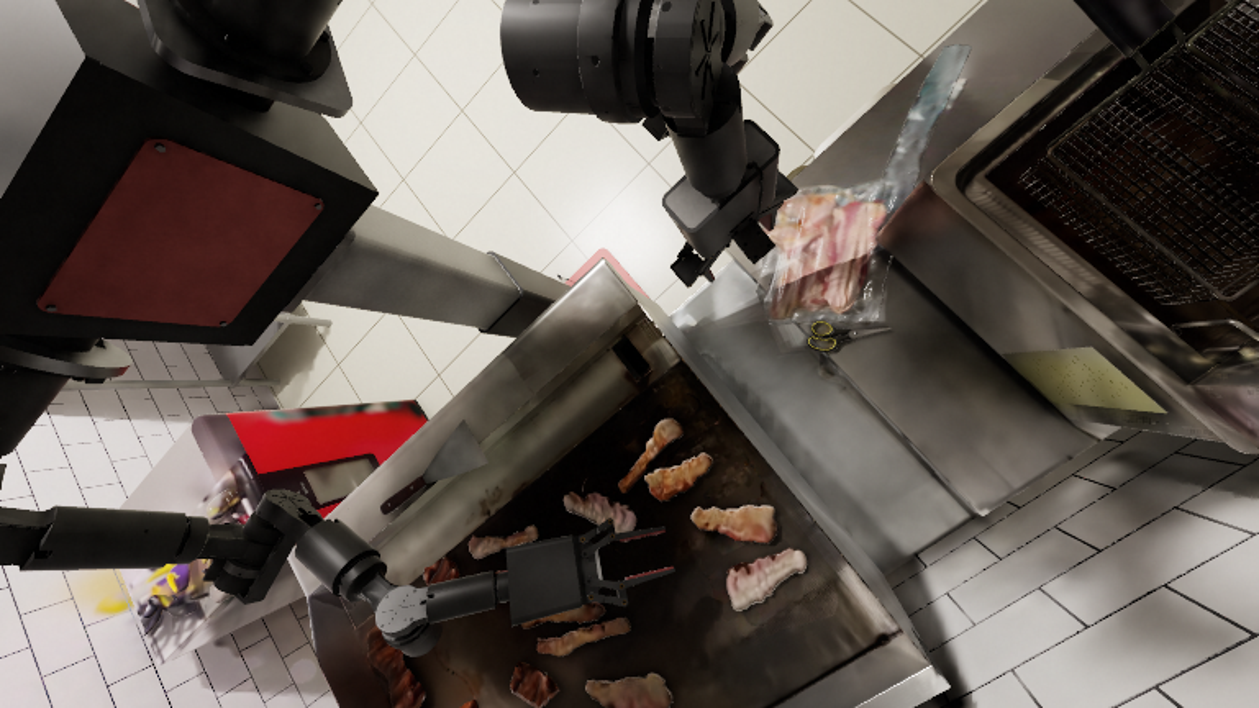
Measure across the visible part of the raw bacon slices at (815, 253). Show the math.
Physical size ≈ 21.8 cm
Endpoints: (815, 197), (815, 308)
Size in the image = 308 − 197 = 111 px
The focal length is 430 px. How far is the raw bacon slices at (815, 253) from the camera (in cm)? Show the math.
Depth = focal length × physical size / size in the image = 430 × 21.8 / 111 = 84.5 cm
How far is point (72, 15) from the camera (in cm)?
35.0
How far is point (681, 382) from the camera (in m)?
0.702
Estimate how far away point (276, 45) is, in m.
0.404
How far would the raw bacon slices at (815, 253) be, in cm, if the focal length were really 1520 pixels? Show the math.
Depth = focal length × physical size / size in the image = 1520 × 21.8 / 111 = 298.5 cm
